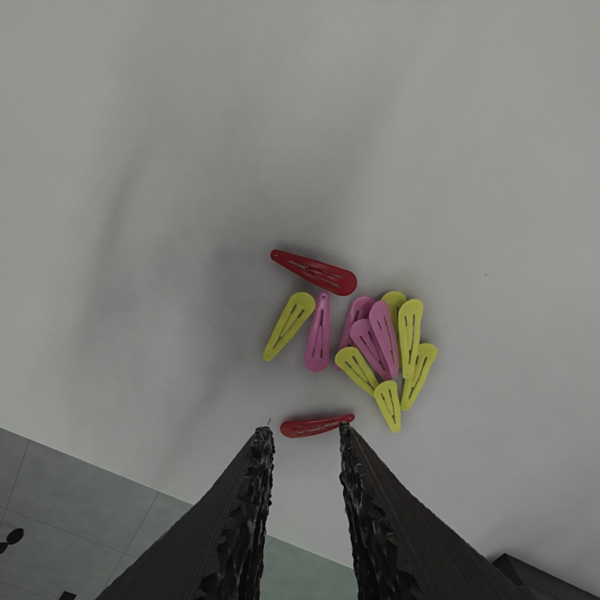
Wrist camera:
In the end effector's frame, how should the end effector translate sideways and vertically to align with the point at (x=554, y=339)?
right by 13.1cm; up by 1.3cm
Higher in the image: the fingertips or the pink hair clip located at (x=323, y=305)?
the pink hair clip located at (x=323, y=305)
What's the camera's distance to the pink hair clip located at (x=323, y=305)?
12.7cm
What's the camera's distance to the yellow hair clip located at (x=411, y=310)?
12.2cm
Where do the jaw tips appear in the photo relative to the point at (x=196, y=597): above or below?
above
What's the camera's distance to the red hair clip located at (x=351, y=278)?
12.4cm
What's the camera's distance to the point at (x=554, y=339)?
13.4cm
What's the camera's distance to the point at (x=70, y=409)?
15.3cm
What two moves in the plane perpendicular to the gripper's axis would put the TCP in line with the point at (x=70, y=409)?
left by 13.9cm; down by 3.6cm
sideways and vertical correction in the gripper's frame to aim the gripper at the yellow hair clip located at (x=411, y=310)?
right by 5.1cm; up by 3.1cm
